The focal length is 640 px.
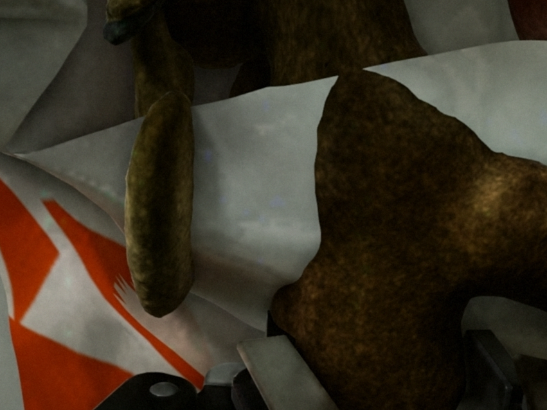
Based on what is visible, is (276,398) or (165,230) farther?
(165,230)

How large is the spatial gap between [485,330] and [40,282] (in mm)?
109

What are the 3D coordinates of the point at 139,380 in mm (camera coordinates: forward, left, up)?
(118, 25, -33)

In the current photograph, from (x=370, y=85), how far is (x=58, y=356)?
0.314ft

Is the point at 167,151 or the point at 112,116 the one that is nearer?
the point at 167,151

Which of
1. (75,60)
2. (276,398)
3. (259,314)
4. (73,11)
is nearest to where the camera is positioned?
(276,398)

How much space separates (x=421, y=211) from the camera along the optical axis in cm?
13.2

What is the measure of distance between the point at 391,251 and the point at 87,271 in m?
0.07

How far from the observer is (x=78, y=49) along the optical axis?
0.14 metres

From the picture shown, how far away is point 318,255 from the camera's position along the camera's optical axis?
0.14m

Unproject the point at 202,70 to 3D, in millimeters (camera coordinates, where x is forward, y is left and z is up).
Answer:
(166, 18, 35)

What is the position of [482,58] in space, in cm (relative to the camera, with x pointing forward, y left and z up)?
(13.0, -4.2, 2.9)

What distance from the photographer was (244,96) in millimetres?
127

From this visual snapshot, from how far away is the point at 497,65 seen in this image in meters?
0.13

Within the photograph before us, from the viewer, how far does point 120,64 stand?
5.86 inches

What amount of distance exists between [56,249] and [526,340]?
118 millimetres

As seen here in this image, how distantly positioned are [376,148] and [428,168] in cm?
1.1

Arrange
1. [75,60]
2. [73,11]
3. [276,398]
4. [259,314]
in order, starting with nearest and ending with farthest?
[276,398] < [73,11] < [75,60] < [259,314]

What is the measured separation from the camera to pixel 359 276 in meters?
0.14

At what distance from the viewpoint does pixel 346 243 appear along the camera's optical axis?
0.444 ft

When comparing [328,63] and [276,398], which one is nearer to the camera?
[276,398]

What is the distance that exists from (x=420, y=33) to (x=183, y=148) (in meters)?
0.08

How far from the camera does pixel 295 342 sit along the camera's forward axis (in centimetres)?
14.4
